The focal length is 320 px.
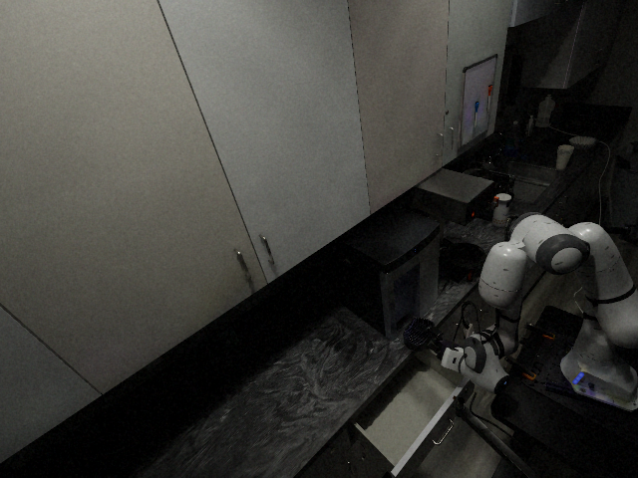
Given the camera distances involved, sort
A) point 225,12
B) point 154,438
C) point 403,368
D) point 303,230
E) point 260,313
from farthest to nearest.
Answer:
point 260,313 > point 403,368 > point 154,438 > point 303,230 > point 225,12

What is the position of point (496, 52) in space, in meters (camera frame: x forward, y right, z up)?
(1.415, 0.817, 0.853)

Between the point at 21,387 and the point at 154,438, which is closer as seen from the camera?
the point at 21,387

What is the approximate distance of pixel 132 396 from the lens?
123.7 centimetres

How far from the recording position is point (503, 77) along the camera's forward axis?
69.79 inches

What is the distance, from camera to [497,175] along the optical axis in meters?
1.917

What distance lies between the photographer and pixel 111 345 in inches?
31.27

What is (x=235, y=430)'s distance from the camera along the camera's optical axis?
114.4 centimetres

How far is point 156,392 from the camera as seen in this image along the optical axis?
1294 mm

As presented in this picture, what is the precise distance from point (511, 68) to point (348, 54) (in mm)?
1787

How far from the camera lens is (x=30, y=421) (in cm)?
74.5

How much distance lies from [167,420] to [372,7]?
1535mm

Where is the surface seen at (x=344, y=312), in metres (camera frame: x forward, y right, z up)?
(1.473, 0.123, -0.336)

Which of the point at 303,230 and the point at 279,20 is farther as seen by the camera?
the point at 303,230

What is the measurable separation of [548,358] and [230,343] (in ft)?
4.110

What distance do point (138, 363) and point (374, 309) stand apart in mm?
802

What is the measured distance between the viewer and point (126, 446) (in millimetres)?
1184

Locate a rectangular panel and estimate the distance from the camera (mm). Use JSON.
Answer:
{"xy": [471, 79], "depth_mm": 1339}
